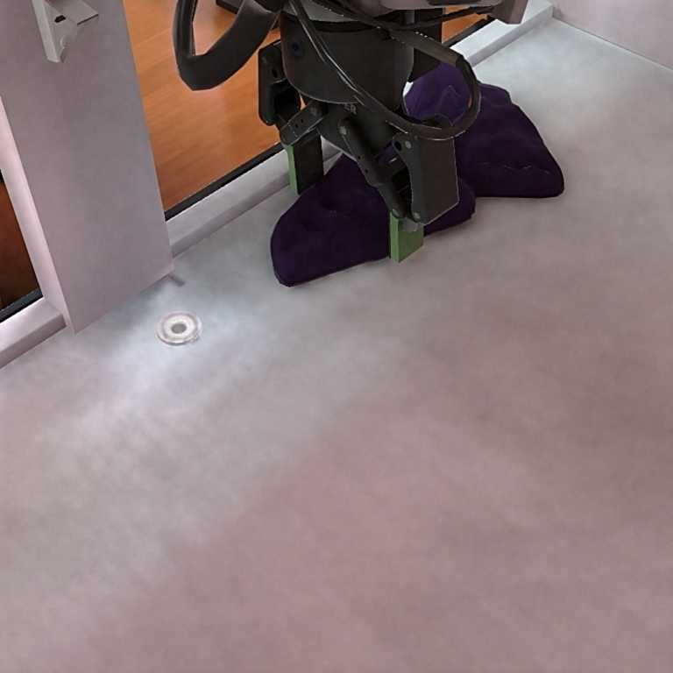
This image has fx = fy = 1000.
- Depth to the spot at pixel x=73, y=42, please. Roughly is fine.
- Around 47 cm.
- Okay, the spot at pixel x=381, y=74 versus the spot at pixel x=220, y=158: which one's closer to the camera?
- The spot at pixel x=381, y=74.
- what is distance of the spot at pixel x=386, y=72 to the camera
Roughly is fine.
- Around 54 cm.
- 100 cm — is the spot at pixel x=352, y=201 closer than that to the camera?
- Yes.
